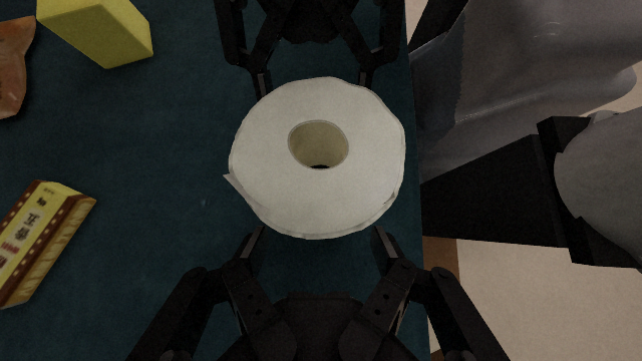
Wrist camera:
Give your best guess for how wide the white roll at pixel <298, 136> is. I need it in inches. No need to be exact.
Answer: 5 inches
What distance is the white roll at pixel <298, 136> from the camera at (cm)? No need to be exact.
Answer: 15 centimeters
